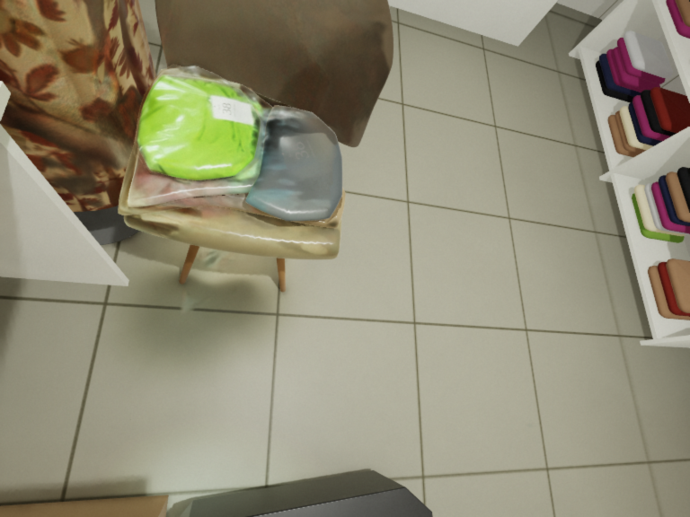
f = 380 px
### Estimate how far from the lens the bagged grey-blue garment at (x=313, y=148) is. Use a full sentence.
From where the picture was taken, the bagged grey-blue garment at (x=313, y=148) is about 702 mm away.

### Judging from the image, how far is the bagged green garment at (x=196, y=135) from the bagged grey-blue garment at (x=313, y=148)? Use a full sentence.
The distance of the bagged green garment at (x=196, y=135) from the bagged grey-blue garment at (x=313, y=148) is about 202 mm.

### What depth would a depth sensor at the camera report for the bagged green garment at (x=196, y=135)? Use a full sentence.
From the viewpoint of this photo, the bagged green garment at (x=196, y=135) is 614 mm away.

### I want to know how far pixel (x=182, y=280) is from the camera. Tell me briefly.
The camera's distance to pixel (x=182, y=280) comes out to 1097 mm.

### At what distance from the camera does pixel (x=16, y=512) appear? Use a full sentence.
Judging by eye, pixel (x=16, y=512) is 815 mm from the camera.

